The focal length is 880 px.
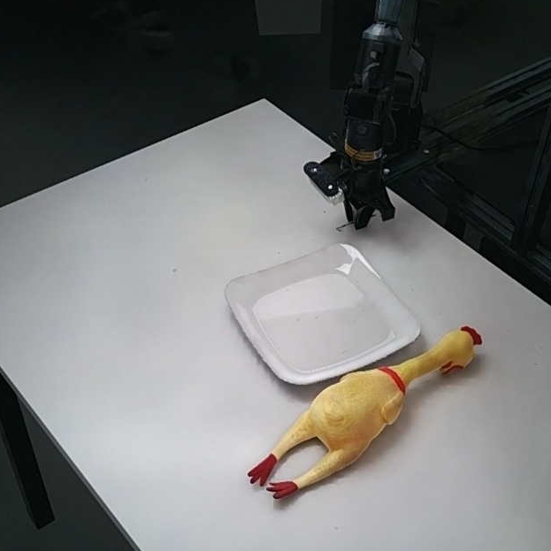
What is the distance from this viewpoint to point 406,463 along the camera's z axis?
3.633 ft

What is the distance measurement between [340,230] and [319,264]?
0.100 meters

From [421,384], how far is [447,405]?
0.153ft

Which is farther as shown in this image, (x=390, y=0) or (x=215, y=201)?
(x=215, y=201)

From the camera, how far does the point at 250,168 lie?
1547mm

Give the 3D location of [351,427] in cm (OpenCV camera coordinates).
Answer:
(9.3, 18.5, 107.4)

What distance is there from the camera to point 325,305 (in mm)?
1298

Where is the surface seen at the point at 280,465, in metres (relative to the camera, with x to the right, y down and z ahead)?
(0.007, 0.238, 1.104)

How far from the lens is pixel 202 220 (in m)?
1.444

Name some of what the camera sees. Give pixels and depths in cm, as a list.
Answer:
- white plate [280,309]: 129.2 cm
- yellow rubber chicken [358,402]: 108.5 cm

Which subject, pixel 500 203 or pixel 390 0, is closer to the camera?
pixel 390 0

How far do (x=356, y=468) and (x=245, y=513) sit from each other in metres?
0.152

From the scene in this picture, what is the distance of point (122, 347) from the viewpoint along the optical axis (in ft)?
4.081

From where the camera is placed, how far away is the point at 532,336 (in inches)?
49.82

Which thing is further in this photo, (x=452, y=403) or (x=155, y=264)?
(x=155, y=264)

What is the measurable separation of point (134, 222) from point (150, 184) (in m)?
0.102

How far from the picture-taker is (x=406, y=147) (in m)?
1.532

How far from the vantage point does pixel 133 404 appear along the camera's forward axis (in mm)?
1171
